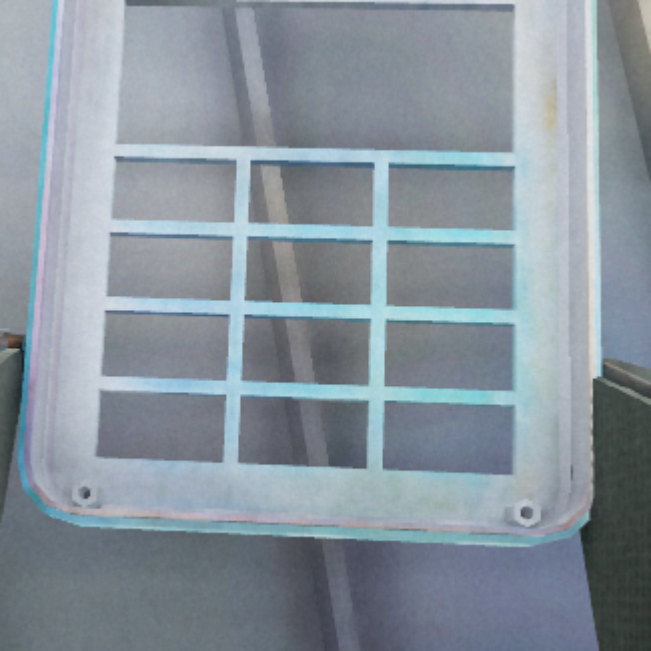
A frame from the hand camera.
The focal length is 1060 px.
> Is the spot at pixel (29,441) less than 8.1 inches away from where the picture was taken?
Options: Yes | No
Yes
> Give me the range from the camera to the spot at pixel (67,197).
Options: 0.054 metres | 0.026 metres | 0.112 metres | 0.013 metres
0.112 metres
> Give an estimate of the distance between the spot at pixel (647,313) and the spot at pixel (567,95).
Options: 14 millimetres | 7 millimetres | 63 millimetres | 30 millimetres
63 millimetres
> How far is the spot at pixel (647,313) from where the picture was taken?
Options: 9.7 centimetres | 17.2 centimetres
17.2 centimetres
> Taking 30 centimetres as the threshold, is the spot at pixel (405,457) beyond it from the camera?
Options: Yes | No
No
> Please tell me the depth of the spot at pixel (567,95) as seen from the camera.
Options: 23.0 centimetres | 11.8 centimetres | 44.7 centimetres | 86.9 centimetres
11.8 centimetres
